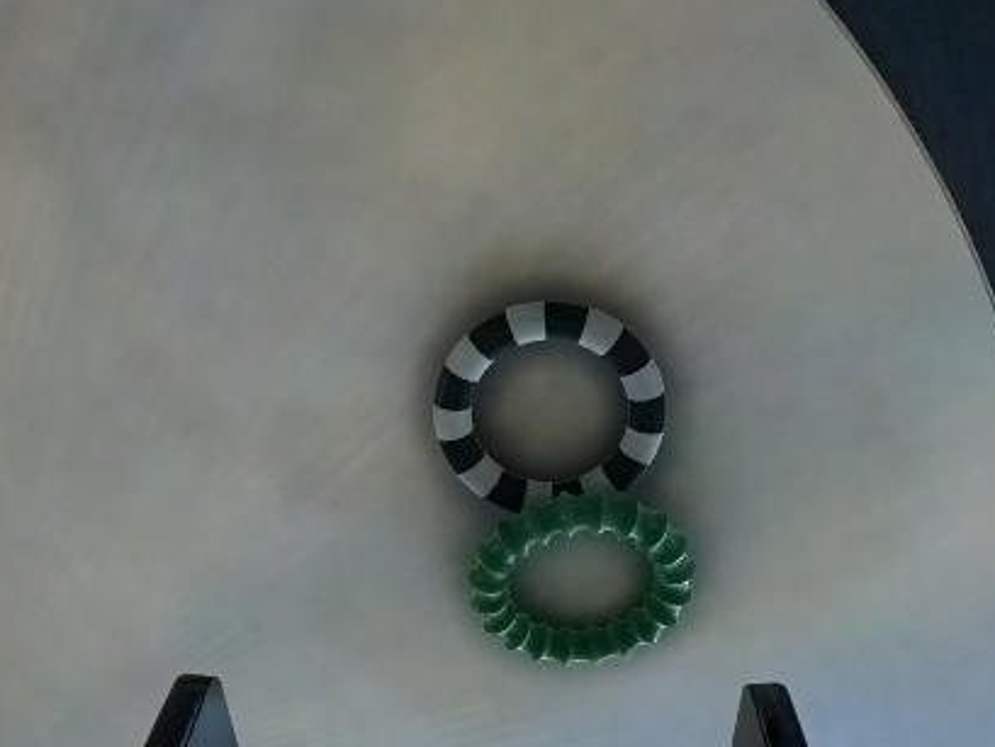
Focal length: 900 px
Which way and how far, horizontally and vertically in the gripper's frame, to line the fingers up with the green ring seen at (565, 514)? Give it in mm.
Go 19 millimeters right and 12 millimeters down.
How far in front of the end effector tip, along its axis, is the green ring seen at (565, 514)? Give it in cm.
7.9 centimeters ahead.
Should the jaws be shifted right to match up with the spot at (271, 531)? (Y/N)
N
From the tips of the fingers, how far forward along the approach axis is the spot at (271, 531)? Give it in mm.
Around 101 millimeters to go.
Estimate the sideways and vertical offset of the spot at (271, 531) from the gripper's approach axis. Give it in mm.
Move 67 millimeters left and 32 millimeters down.
